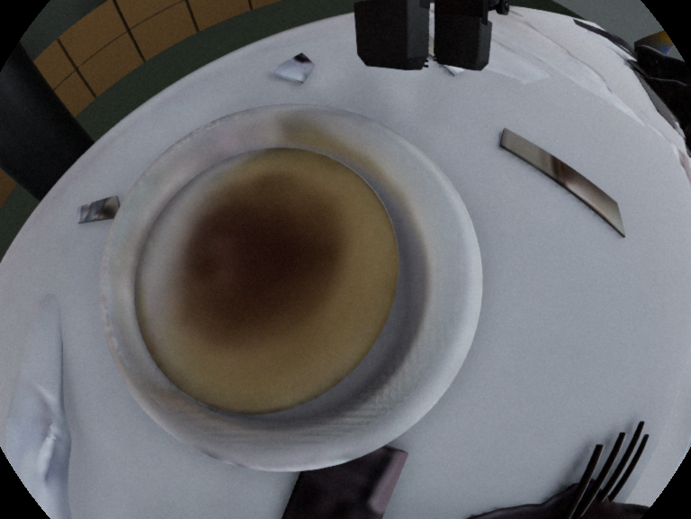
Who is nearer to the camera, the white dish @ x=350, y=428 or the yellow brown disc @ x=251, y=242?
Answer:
white dish
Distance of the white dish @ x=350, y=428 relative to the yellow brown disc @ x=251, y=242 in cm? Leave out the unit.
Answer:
6.7
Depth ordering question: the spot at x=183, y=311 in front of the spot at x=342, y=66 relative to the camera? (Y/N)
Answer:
Y
